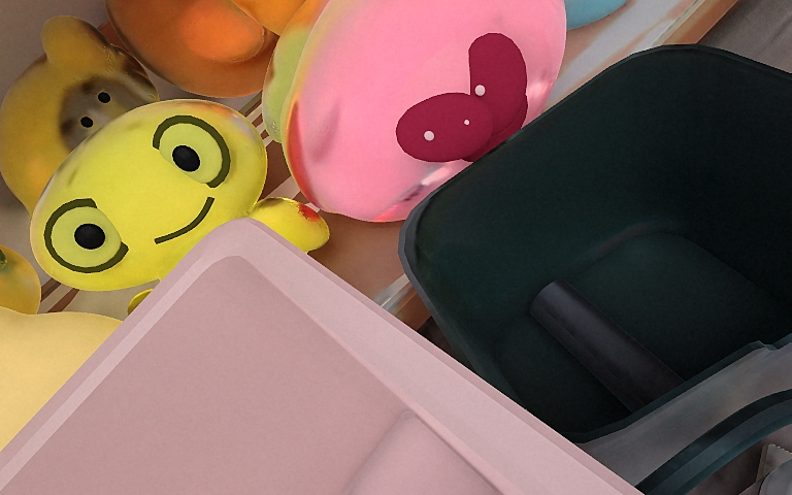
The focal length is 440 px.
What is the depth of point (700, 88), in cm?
19.9
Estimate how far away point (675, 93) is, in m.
0.209
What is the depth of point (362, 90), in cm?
22.3
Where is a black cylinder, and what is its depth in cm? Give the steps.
Position in the image: (593, 332)
Opposite edges: (585, 367), (620, 327)
Size in the image = √((620 - 585)² + (367 - 327)²) = 53 px
True size ≈ 3.0 cm
Depth = focal length · true size / size in the image = 440 · 3.0 / 53 = 24.9 cm
